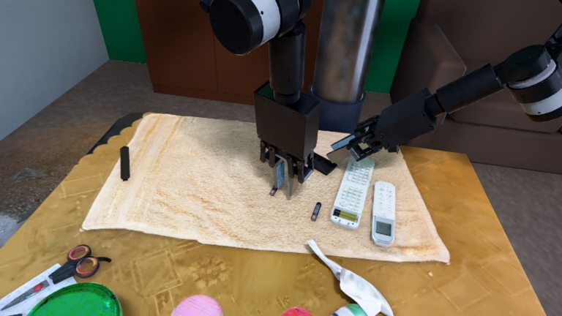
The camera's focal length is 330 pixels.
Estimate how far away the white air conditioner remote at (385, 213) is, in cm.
64.5
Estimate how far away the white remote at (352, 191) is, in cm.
64.8
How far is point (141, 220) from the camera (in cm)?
60.6
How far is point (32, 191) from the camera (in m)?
1.682
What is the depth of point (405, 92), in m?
2.213
